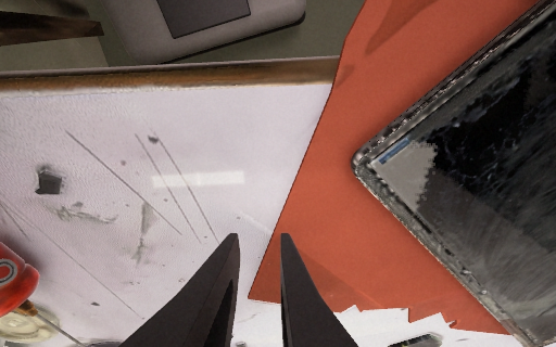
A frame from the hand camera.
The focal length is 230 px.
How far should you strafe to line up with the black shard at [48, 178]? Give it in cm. left: 9.6 cm
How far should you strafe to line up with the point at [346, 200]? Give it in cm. right: 4.2 cm
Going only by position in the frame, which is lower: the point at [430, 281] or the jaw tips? the point at [430, 281]
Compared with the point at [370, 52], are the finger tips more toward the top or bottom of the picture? bottom
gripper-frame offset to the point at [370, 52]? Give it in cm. right: 4.1 cm, up: 6.3 cm and forward: 3.4 cm
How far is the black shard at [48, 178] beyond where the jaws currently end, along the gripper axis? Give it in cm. 2.6 cm
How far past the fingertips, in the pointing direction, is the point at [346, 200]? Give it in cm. 3.2 cm
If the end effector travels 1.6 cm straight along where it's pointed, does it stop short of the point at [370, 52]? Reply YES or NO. YES
